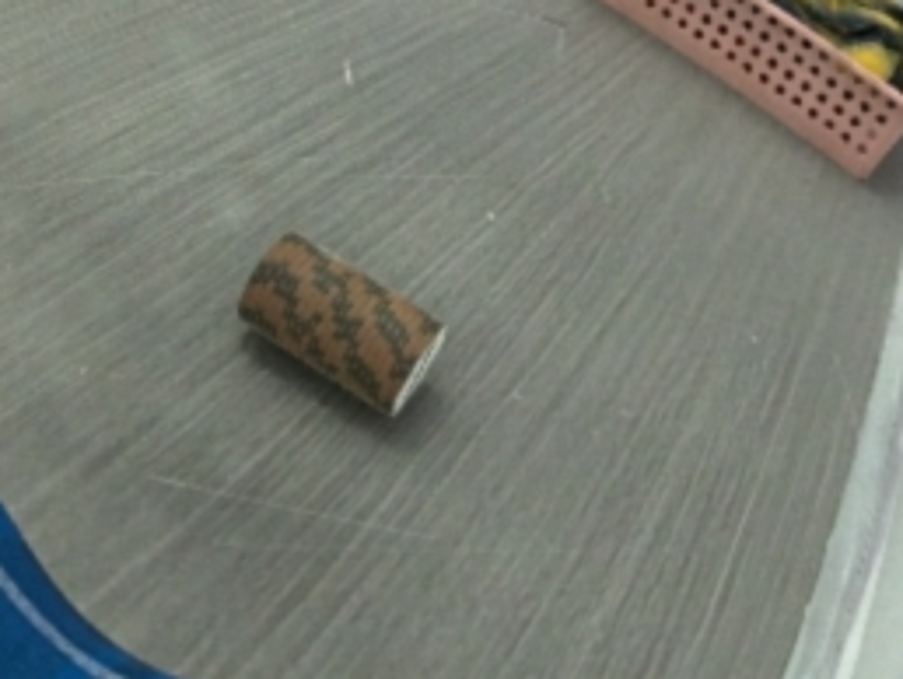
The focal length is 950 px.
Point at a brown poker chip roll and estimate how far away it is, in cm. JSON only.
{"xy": [320, 327], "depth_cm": 32.9}
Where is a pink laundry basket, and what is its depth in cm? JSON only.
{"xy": [687, 43], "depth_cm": 66.0}
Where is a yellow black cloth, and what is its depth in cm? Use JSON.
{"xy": [890, 40], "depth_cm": 60.3}
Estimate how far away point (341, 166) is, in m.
0.448
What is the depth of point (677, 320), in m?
0.441
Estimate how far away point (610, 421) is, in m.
0.381
